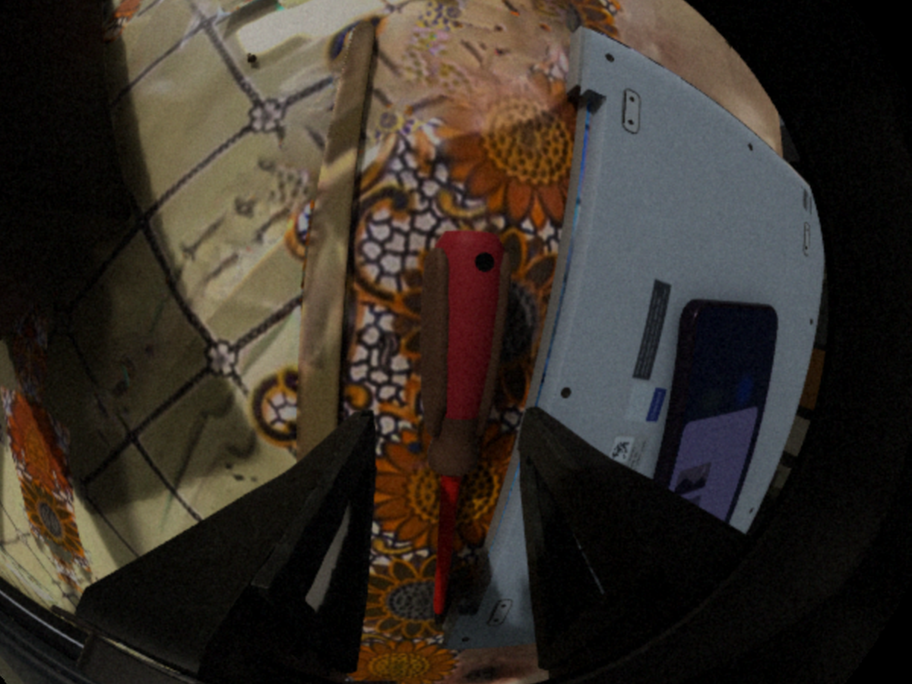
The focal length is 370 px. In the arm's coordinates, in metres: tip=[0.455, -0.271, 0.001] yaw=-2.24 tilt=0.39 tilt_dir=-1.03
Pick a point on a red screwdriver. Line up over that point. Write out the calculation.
Red screwdriver: pixel (464, 269)
Going straight down, the gripper lands at: (435, 401)
Error right in the image ≈ 0.009 m
Error up in the image ≈ 0.044 m
Image right, in the arm's axes = (cos(yaw), sin(yaw)) = (cos(-2.24), sin(-2.24)) = (-0.620, -0.784)
Image up, in the arm's axes = (-sin(yaw), cos(yaw)) = (0.784, -0.620)
Move = error right · image right + error up · image up = 0.009 · (-0.620, -0.784) + 0.044 · (0.784, -0.620) = (0.029, -0.034) m
Goal = tip + move = (0.455, -0.271) + (0.029, -0.034) = (0.484, -0.305) m
Length of the move = √(0.029² + (-0.034)²) = 0.045 m
Lined up before moving (within 0.02 m)? 0.045 ≥ 0.02, so no
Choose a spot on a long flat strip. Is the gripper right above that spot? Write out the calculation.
Long flat strip: pixel (319, 365)
Going straight down, the gripper lands at: (435, 401)
Error right in the image ≈ -0.041 m
Error up in the image ≈ 0.010 m
Image right, in the arm's axes = (cos(yaw), sin(yaw)) = (cos(-2.24), sin(-2.24)) = (-0.620, -0.784)
Image up, in the arm's axes = (-sin(yaw), cos(yaw)) = (0.784, -0.620)
Move = error right · image right + error up · image up = -0.041 · (-0.620, -0.784) + 0.010 · (0.784, -0.620) = (0.033, 0.026) m
Goal = tip + move = (0.455, -0.271) + (0.033, 0.026) = (0.488, -0.245) m
Length of the move = √(0.033² + 0.026²) = 0.042 m
Lined up (within 0.02 m)? 0.042 ≥ 0.02, so no
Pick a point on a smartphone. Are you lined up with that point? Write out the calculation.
Smartphone: pixel (722, 368)
Going straight down, the gripper lands at: (435, 401)
Error right in the image ≈ 0.130 m
Error up in the image ≈ 0.005 m
Image right, in the arm's axes = (cos(yaw), sin(yaw)) = (cos(-2.24), sin(-2.24)) = (-0.620, -0.784)
Image up, in the arm's axes = (-sin(yaw), cos(yaw)) = (0.784, -0.620)
Move = error right · image right + error up · image up = 0.130 · (-0.620, -0.784) + 0.005 · (0.784, -0.620) = (-0.077, -0.105) m
Goal = tip + move = (0.455, -0.271) + (-0.077, -0.105) = (0.378, -0.376) m
Length of the move = √((-0.077)² + (-0.105)²) = 0.130 m
Lined up (within 0.02 m)? 0.130 ≥ 0.02, so no
